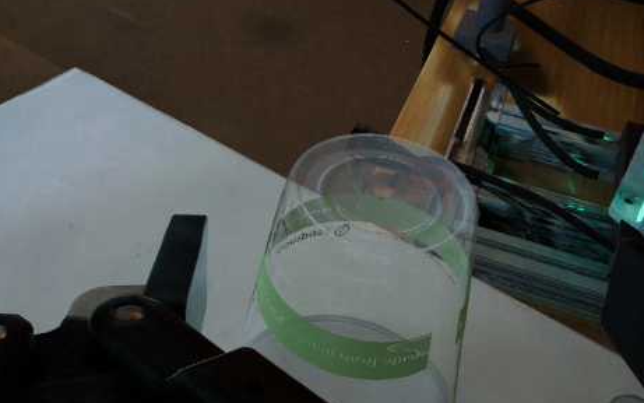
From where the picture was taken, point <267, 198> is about 37 cm away.
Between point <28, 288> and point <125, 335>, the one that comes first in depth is point <125, 335>.
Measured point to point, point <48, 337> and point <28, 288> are 22 cm apart.
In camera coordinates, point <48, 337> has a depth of 11 cm.
